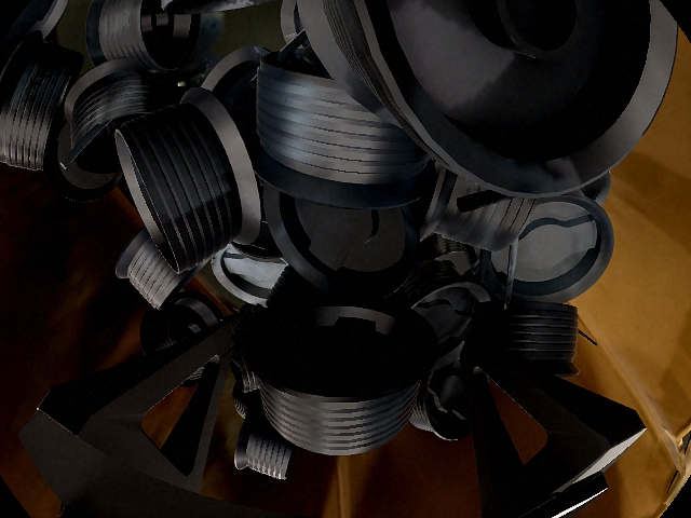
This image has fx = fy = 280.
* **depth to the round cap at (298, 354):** 114 mm
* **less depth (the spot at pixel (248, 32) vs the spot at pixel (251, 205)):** the spot at pixel (251, 205)
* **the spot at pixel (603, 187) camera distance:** 126 mm
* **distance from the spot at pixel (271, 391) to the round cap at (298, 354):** 30 mm
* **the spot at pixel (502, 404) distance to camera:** 256 mm
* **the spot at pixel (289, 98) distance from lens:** 64 mm
